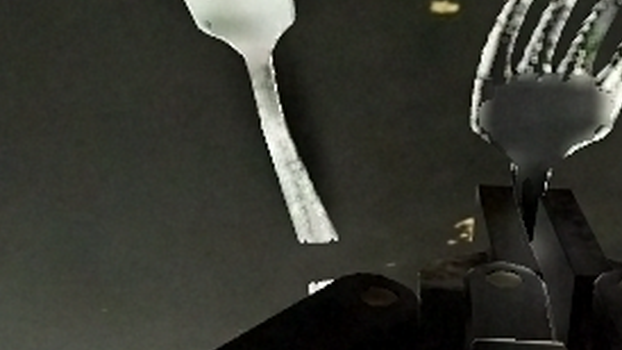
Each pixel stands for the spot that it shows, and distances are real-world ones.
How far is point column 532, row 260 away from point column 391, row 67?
Roughly 96 mm.
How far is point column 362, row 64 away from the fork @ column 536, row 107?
Roughly 79 mm.
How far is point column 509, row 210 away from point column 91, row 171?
Roughly 147 mm.
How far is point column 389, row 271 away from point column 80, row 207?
Roughly 103 mm.
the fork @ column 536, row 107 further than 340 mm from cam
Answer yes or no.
No.
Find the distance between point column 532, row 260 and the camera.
Roughly 136 mm.
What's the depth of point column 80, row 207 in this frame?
Roughly 275 mm.
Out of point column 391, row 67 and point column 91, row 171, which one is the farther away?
Point column 91, row 171.
